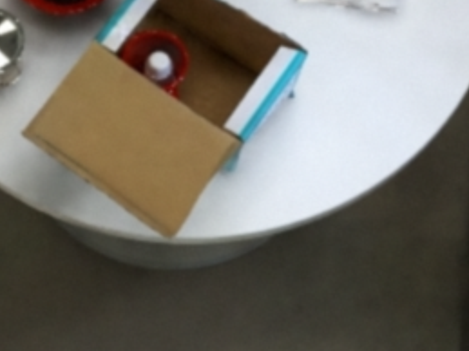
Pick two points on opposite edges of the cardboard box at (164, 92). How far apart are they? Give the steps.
Physical span ≈ 23.8 cm
Opposite edges: (94, 38), (240, 151)
Apparent span = √((240 - 94)² + (151 - 38)²) = 185 px
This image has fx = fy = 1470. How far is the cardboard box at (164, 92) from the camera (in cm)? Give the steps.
Distance from the camera = focal length · physical span / apparent span = 1470 · 23.8 / 185 = 189.1 cm
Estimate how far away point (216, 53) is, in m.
2.051
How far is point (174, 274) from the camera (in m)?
2.671
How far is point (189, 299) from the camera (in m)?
2.650
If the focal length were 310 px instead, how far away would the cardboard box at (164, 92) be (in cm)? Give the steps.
Distance from the camera = focal length · physical span / apparent span = 310 · 23.8 / 185 = 39.9 cm
